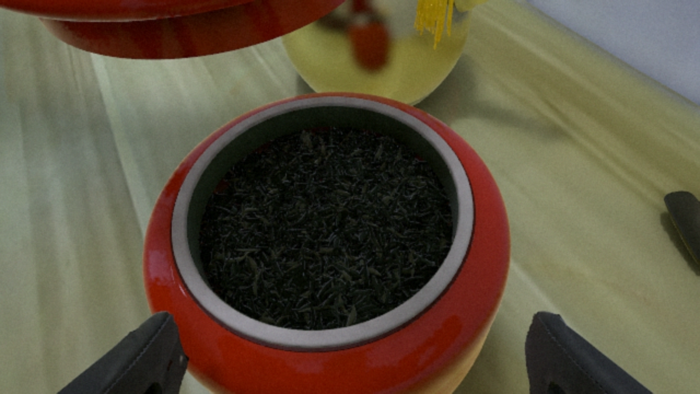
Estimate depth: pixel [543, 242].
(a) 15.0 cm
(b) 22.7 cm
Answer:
b
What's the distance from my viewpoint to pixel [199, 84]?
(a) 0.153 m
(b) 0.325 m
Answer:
b
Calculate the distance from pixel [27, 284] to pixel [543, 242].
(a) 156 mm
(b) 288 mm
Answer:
b
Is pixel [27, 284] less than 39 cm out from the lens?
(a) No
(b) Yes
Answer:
b
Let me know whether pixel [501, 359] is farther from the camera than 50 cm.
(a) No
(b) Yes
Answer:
a
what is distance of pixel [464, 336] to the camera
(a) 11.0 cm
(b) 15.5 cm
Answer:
a
